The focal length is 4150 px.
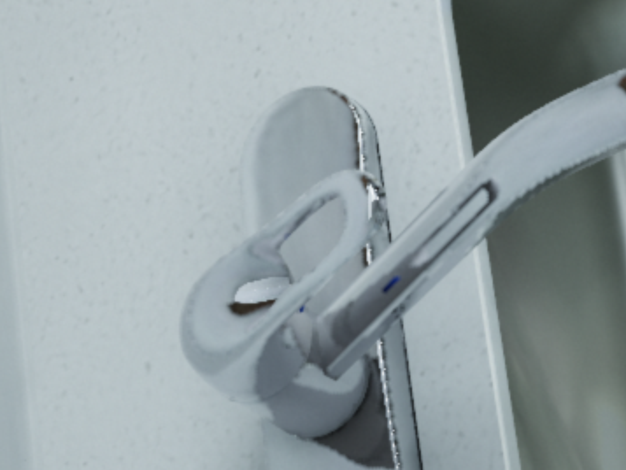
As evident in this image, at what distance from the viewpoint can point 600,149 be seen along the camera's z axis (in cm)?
136.6

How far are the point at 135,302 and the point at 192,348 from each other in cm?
14.9

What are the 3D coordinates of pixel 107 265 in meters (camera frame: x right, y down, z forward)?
(-0.081, 0.012, 1.641)

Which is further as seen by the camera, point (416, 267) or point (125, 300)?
point (125, 300)

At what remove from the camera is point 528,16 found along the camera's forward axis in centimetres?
168.0

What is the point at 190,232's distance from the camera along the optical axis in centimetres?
162.5

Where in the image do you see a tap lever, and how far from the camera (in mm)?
(255, 300), 1470 mm

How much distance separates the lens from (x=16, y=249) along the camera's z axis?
1667mm

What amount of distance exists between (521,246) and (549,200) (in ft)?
0.154

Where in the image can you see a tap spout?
(588, 132)

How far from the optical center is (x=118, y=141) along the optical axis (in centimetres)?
165.8

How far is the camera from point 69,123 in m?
1.674

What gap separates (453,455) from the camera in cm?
153.0

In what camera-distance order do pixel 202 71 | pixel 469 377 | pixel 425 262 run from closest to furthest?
pixel 425 262 → pixel 469 377 → pixel 202 71

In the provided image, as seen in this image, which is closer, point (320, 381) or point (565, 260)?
point (320, 381)

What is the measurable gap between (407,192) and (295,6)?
0.334 feet

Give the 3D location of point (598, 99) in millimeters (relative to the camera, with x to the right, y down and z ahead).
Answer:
(94, -45, 1367)

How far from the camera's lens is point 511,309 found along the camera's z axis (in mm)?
1586

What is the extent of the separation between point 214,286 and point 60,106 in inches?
8.83
